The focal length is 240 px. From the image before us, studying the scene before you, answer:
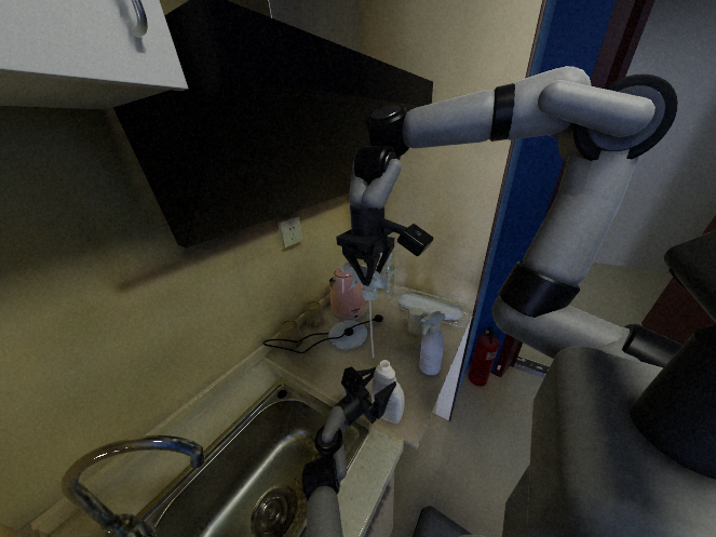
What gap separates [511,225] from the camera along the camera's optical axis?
4.120 feet

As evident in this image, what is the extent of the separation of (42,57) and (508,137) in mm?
499

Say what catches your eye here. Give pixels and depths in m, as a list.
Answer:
- chrome tap [135,529]: 0.454 m
- red fire extinguisher [477,371]: 1.551 m
- swivel spout [167,442]: 0.379 m
- sink strainer plug [271,514]: 0.628 m

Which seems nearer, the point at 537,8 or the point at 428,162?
the point at 537,8

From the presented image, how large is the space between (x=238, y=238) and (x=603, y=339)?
0.833 metres

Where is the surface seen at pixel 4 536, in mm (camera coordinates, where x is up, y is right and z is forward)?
(-505, -662, 447)

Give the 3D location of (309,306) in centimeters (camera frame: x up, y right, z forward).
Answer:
(-16.8, -20.5, 102.7)

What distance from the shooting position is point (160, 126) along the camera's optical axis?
0.429 meters

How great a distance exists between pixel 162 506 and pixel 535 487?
77.5 centimetres

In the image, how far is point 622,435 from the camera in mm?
180

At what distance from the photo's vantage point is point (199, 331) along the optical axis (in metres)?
0.706

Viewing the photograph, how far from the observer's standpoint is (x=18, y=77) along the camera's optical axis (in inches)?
10.34

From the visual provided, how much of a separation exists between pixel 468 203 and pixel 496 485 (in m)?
1.358

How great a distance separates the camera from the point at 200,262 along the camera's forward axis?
2.216ft

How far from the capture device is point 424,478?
3.842 feet

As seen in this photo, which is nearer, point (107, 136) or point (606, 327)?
point (606, 327)

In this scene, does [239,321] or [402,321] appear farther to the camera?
[402,321]

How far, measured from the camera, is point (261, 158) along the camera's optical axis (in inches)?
19.08
